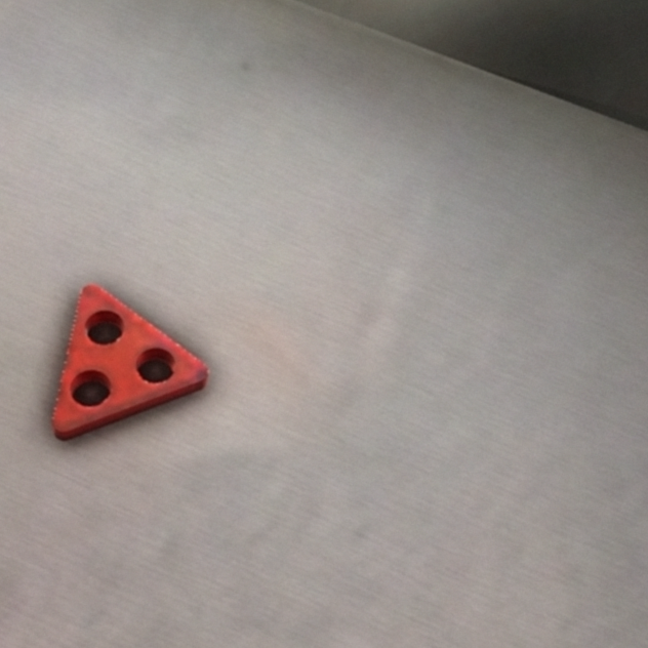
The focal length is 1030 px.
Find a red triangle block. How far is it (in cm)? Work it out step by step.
Position in the image: (191, 375)
Edges: (65, 359), (200, 389)
Apparent span = sqrt((200 - 65)**2 + (389 - 359)**2) = 138 px
True span ~ 4.6 cm
Depth = focal length * true span / apparent span = 1030 * 4.6 / 138 = 34.3 cm
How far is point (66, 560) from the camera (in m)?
0.318
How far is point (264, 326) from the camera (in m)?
0.374
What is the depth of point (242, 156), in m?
0.412
